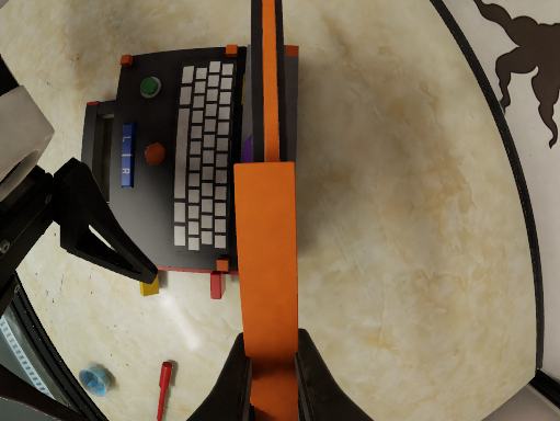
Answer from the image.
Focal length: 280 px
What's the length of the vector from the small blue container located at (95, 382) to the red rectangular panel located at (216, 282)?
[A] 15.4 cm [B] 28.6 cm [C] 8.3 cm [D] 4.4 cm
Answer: B
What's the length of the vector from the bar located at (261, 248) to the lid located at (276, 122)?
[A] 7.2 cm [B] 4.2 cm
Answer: B
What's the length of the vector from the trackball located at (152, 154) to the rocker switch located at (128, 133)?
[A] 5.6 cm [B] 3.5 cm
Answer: B
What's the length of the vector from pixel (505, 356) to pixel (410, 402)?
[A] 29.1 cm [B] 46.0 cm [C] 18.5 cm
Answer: C
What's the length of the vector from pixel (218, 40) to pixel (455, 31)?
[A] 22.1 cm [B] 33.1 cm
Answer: B
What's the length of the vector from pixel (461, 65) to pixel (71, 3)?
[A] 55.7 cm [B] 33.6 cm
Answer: A
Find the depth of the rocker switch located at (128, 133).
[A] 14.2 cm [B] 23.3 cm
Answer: B
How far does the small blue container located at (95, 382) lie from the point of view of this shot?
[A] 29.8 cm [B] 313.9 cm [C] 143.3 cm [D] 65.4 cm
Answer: A
